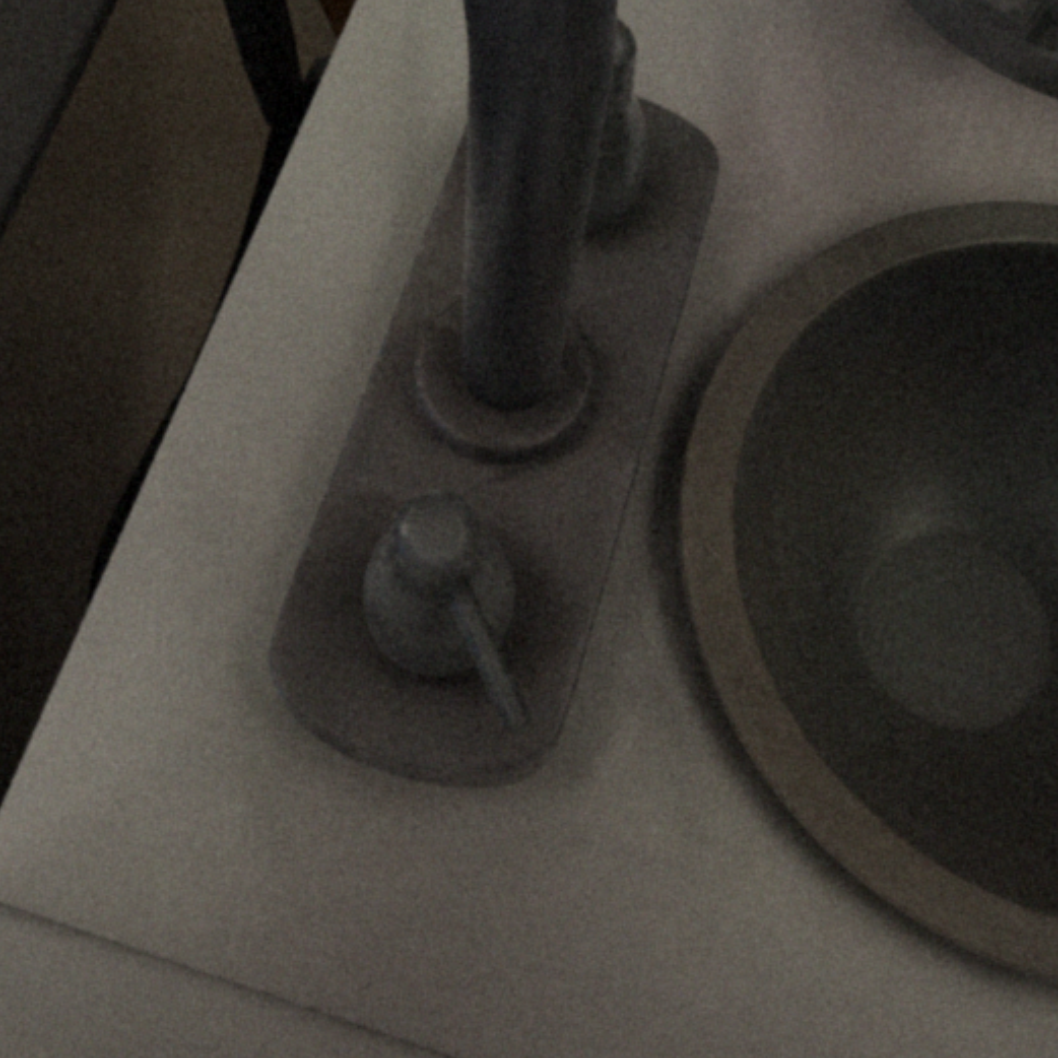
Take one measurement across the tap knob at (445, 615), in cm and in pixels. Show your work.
True size: about 2.6 cm
Edge pixels: (368, 626), (513, 607)
Apparent size = sqrt((513 - 368)^2 + (626 - 607)^2) = 146 px
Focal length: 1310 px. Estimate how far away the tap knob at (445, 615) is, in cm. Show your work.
Distance = focal length * true size / apparent size = 1310 * 2.6 / 146 = 23.3 cm
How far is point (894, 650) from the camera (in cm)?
32.5
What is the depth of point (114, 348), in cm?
127.6
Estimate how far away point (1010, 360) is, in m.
0.323
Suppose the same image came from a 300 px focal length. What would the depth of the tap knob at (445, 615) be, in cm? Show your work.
Distance = focal length * true size / apparent size = 300 * 2.6 / 146 = 5.3 cm
